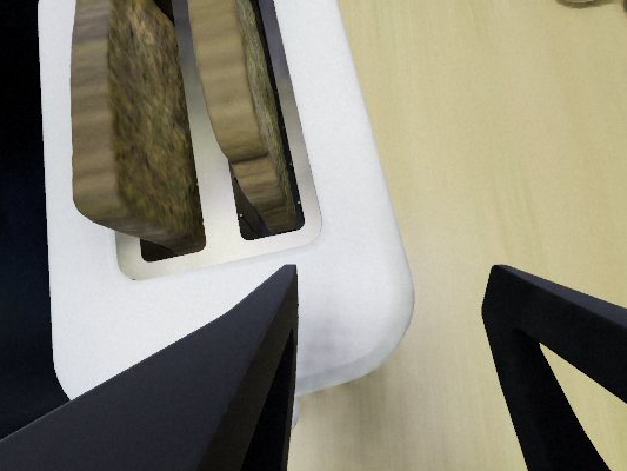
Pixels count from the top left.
Operator: How much farther than the spot at pixel (305, 367) is the spot at pixel (159, 64) from the camera?
Robot: 3.7 cm.
Operator: The brown toast slice at (221, 50) — depth?
Robot: 11.9 cm.
Operator: Depth to the spot at pixel (282, 460), please.
Robot: 7.1 cm.
Operator: Range to the spot at pixel (26, 231)?
Robot: 67.5 cm.
Operator: Depth estimate for the spot at pixel (137, 190), please.
Robot: 13.7 cm.
Operator: From where this photo was taken, how far away is the spot at pixel (198, 246)?
Robot: 18.4 cm.
Operator: At what distance from the camera does the spot at pixel (368, 318) appear?
Robot: 14.7 cm.
Operator: How far is the spot at pixel (305, 367) from the brown toast slice at (221, 50)?
Robot: 10.7 cm.
